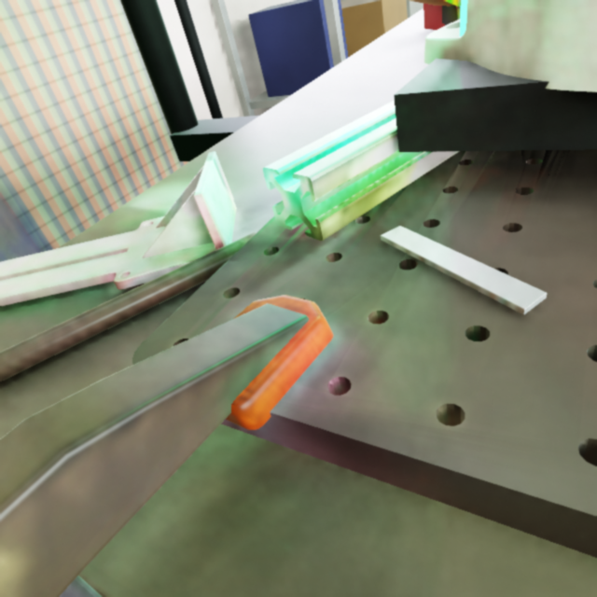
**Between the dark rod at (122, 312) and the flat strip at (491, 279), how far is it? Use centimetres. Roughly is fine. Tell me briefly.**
Best guess: 12cm.

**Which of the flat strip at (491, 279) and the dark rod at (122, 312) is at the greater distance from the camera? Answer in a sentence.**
The farther one is the dark rod.

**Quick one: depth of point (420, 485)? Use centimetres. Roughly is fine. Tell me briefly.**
About 9cm.

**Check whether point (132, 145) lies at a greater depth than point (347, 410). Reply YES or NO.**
YES.

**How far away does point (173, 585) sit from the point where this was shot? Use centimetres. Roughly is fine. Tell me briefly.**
Depth: 9cm.

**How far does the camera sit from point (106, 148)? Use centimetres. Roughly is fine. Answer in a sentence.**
That's 93cm.

